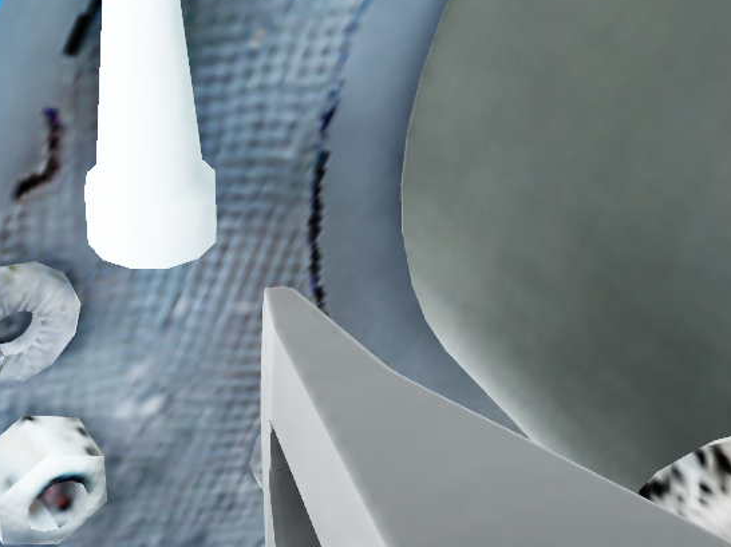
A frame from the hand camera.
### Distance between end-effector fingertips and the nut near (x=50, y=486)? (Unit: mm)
63 millimetres

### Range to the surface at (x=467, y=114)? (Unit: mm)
213 millimetres

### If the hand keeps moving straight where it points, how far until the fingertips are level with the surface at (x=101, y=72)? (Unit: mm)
39 millimetres

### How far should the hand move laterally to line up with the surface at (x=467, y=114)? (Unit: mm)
45 millimetres right

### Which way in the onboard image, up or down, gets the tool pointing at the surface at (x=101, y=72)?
up

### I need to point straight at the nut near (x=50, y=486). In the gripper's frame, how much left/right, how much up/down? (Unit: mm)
9 millimetres left, then 49 millimetres down

